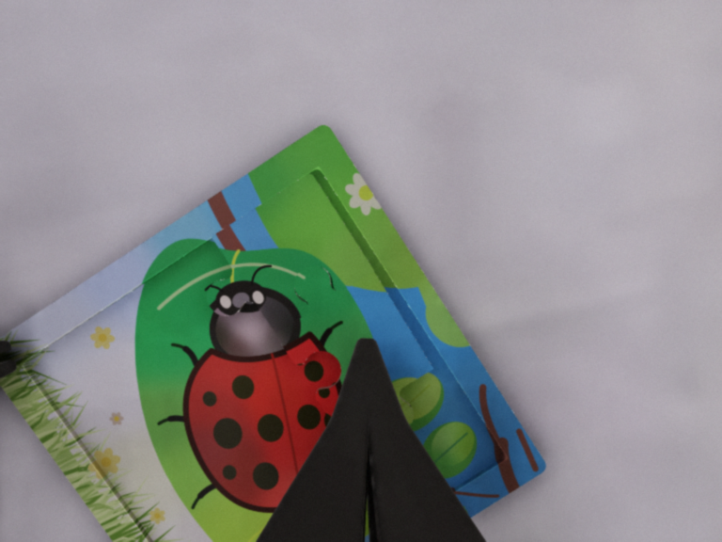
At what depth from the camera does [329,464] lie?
0.271 feet

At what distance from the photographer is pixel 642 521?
173mm

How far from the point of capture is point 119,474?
0.547 ft

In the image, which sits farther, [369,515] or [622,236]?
[622,236]

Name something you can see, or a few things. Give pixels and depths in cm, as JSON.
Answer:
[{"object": "ladybug puzzle board", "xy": [219, 390], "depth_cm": 16.5}]

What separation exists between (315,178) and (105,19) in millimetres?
92

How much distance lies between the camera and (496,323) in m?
0.168

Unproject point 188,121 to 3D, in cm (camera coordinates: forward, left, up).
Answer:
(16.2, 6.1, 5.3)

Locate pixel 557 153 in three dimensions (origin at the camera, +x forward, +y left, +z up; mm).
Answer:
(164, -71, 42)

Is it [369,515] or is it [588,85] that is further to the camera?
[588,85]

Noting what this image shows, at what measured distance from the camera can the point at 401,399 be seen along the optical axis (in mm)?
164

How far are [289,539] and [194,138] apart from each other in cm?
13.7

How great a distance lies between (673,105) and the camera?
16.3 centimetres

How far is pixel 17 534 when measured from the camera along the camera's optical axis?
171 millimetres

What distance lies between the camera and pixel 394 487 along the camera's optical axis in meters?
0.078

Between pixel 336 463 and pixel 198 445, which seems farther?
pixel 198 445

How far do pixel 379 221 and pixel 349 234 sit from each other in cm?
1.1

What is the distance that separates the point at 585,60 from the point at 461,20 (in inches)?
1.83
